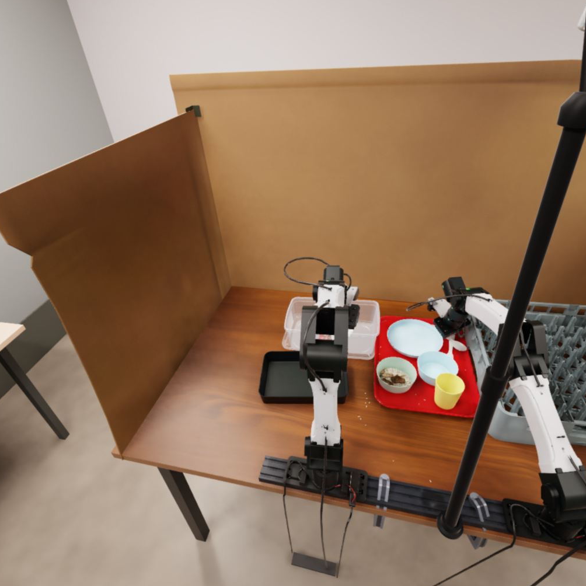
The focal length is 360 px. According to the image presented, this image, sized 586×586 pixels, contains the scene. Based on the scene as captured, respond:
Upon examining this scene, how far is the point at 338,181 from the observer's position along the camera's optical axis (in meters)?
1.239

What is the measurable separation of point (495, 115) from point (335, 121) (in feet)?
1.499

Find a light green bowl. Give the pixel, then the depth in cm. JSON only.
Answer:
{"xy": [395, 363], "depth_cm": 115.8}

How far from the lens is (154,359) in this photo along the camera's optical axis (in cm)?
110.6

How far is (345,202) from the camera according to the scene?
4.189 feet

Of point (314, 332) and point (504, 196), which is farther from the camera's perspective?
point (504, 196)

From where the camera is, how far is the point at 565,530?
28.66 inches

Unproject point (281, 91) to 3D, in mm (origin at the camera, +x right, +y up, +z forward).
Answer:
(-35, 623, 1120)

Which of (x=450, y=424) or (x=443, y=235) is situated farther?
(x=443, y=235)

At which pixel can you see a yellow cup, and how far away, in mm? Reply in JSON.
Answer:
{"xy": [449, 388], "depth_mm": 1063}

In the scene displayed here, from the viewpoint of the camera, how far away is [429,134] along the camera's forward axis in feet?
3.594

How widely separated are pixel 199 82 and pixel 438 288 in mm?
1103

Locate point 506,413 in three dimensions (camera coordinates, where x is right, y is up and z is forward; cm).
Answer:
(53.7, -30.3, 91.2)

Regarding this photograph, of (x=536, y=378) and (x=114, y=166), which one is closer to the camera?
(x=536, y=378)

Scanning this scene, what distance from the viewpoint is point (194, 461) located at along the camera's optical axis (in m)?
0.965

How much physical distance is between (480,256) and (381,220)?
0.370m

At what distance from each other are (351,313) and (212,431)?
52.1cm

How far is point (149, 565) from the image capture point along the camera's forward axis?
1434mm

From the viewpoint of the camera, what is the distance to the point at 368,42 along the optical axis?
2.216 meters
